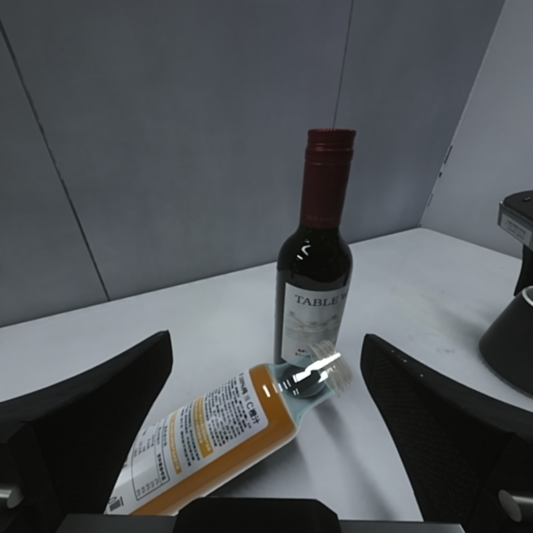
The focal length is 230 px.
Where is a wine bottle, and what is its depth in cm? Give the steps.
Position in the image: (304, 299)
Endpoints: (277, 258), (353, 261)
Apparent size = √((353 − 277)² + (261 − 258)²) = 76 px
Real size ≈ 5.7 cm
Distance from the camera = focal length × real size / apparent size = 230 × 5.7 / 76 = 17.2 cm
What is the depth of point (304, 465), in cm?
18.8
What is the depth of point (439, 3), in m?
0.392
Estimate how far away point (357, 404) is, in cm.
23.1
